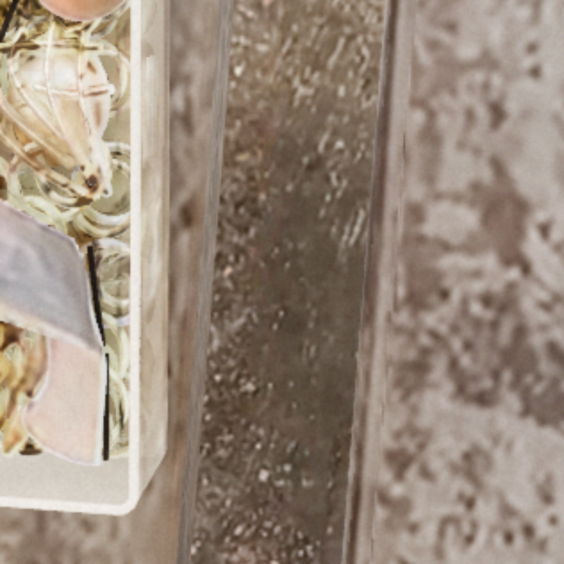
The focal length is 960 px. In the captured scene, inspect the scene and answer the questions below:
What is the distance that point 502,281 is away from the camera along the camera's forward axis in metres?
0.20

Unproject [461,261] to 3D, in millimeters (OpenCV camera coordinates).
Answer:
(36, -5, 198)

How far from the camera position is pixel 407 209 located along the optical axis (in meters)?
0.20

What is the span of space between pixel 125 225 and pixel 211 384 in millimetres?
513

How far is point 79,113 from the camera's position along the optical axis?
189mm

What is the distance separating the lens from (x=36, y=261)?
0.611ft

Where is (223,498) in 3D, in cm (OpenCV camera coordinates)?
(-4.2, 15.1, 71.1)

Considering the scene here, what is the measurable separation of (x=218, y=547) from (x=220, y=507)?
0.03 meters

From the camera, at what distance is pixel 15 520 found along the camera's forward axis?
0.717ft

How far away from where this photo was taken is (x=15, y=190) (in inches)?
7.55

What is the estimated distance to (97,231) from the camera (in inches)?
7.62

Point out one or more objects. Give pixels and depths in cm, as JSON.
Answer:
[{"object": "shell earring", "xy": [58, 54], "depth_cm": 18.7}, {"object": "pale folded sheet", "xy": [25, 293], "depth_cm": 18.7}]

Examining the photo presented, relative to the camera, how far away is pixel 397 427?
0.21 m
